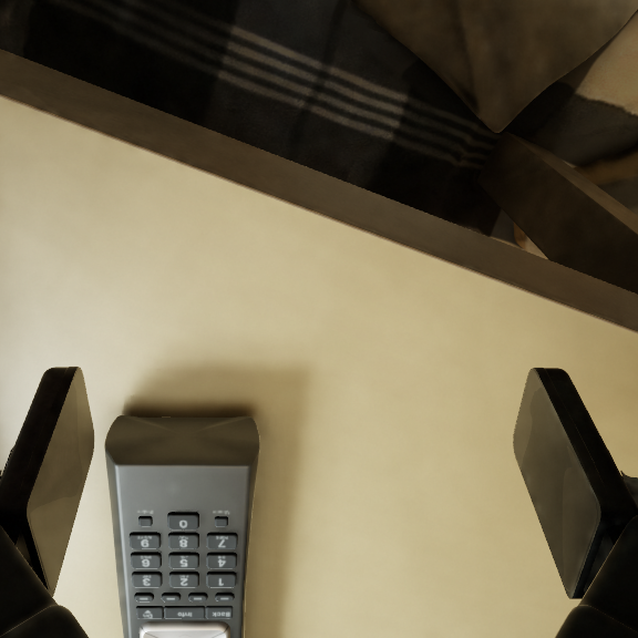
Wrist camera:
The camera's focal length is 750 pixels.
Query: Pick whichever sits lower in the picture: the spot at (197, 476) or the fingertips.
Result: the spot at (197, 476)
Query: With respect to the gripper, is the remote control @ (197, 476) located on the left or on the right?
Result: left
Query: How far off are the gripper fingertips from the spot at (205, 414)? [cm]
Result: 11.4 cm
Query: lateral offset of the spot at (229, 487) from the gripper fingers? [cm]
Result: 2.1 cm to the left
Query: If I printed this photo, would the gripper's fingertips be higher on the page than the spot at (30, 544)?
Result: yes
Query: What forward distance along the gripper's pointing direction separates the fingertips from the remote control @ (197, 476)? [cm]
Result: 4.9 cm
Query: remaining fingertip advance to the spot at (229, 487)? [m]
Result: 0.049 m
